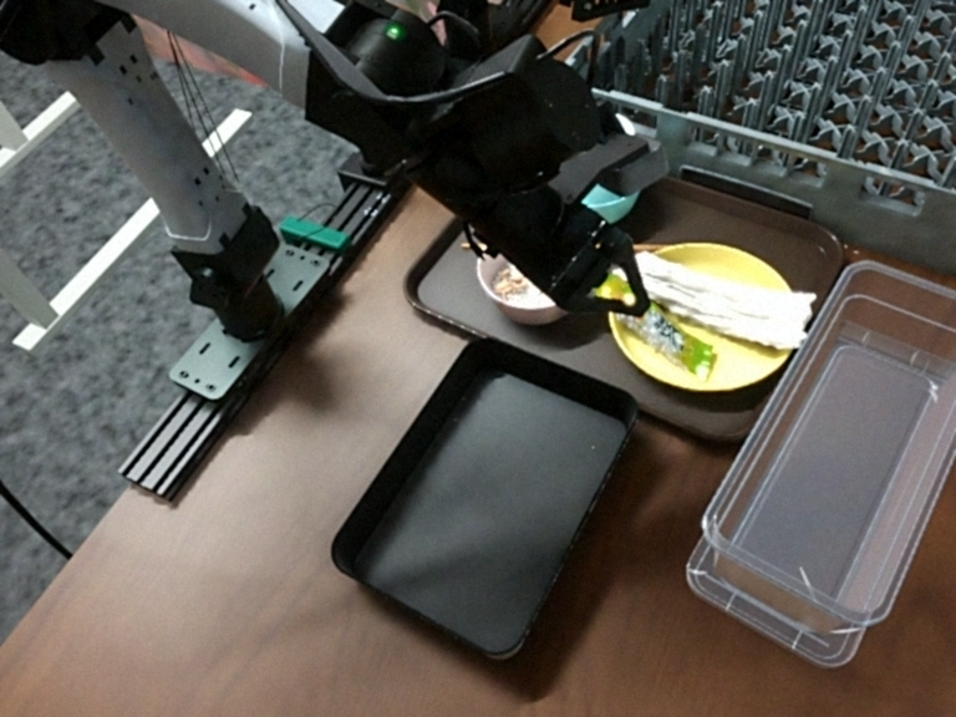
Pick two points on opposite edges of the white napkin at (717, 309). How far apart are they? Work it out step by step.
True size ≈ 5.1 cm
Edge pixels: (712, 328), (725, 281)
Apparent size = √((725 − 712)² + (328 − 281)²) = 49 px
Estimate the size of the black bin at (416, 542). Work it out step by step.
True size ≈ 26.7 cm
Edge pixels: (415, 614), (548, 359)
Apparent size = √((548 − 415)² + (614 − 359)²) = 288 px
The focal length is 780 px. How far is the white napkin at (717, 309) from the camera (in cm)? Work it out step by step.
Depth = focal length × true size ÷ apparent size = 780 × 5.1 ÷ 49 = 81.2 cm
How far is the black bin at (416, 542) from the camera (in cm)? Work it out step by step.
Depth = focal length × true size ÷ apparent size = 780 × 26.7 ÷ 288 = 72.3 cm
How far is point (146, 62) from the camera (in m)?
0.587
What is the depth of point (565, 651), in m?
0.642
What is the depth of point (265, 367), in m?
0.834
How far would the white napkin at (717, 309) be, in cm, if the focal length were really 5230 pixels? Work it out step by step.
Depth = focal length × true size ÷ apparent size = 5230 × 5.1 ÷ 49 = 544.3 cm
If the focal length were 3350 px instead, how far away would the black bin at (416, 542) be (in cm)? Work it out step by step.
Depth = focal length × true size ÷ apparent size = 3350 × 26.7 ÷ 288 = 310.6 cm
